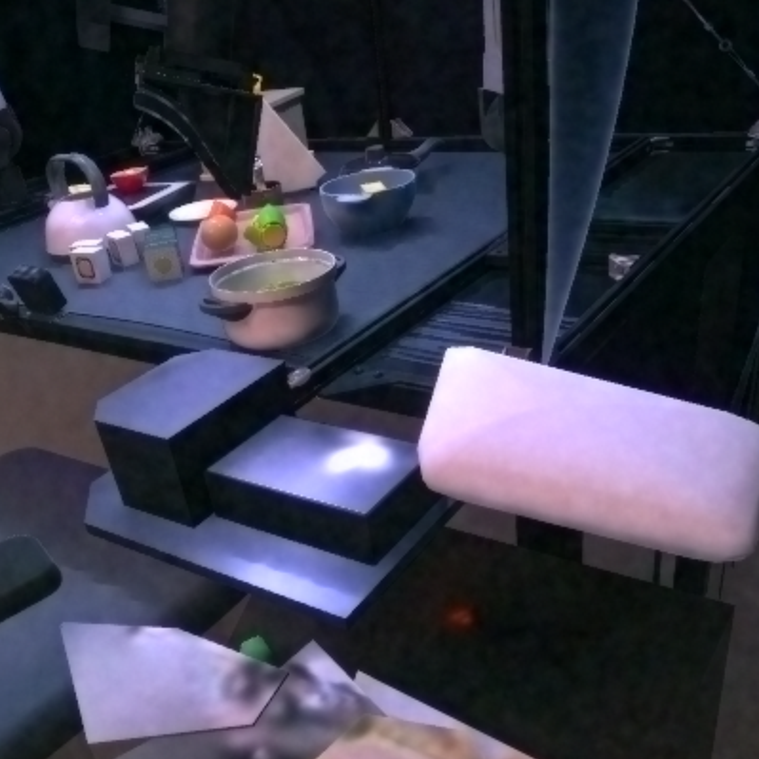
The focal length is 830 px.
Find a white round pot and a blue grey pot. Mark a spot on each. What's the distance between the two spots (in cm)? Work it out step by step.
White round pot: pixel (242, 326), depth ≈ 73.2 cm
Blue grey pot: pixel (347, 200), depth ≈ 95.2 cm
Difference across the image ≈ 21.2 cm
Depth difference = 95.2 - 73.2 = 22.0 cm
Distance = sqrt(difference across the image^2 + depth difference^2) = sqrt(21.2^2 + 22.0^2) = 30.6 cm
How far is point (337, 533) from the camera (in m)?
0.426
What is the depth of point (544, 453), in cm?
11.3
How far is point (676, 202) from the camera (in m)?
0.955
